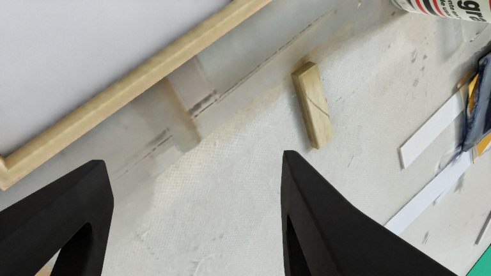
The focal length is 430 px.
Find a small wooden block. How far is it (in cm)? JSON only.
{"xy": [320, 122], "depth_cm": 26.4}
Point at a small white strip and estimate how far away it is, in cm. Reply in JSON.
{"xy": [419, 144], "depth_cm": 35.2}
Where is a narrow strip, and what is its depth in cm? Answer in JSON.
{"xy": [483, 232], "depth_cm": 51.0}
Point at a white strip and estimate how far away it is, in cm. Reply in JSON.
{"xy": [463, 163], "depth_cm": 41.5}
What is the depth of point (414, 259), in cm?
4.9
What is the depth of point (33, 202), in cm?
7.2
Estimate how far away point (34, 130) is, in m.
0.164
